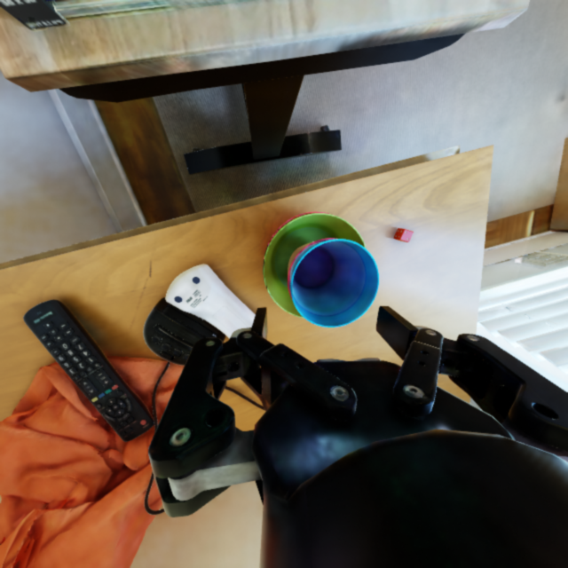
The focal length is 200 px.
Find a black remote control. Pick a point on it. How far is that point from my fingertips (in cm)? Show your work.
Where the fingertips would meet: at (319, 311), depth ≈ 17.1 cm
Black remote control: at (70, 330), depth ≈ 25.9 cm
Ahead = object depth - fingertip depth = 25.9 - 17.1 = 8.8 cm
Right of the fingertips ≈ -30.0 cm
Down from the fingertips ≈ 3.6 cm
Distance = sqrt(ahead^2 + right^2 + down^2) = sqrt(8.8^2 + (-30.0)^2 + 3.6^2) = 31.5 cm
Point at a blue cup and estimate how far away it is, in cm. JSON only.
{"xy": [319, 272], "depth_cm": 25.1}
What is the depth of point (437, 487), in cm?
3.0
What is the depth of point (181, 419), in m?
0.07
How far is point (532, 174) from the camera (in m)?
1.03
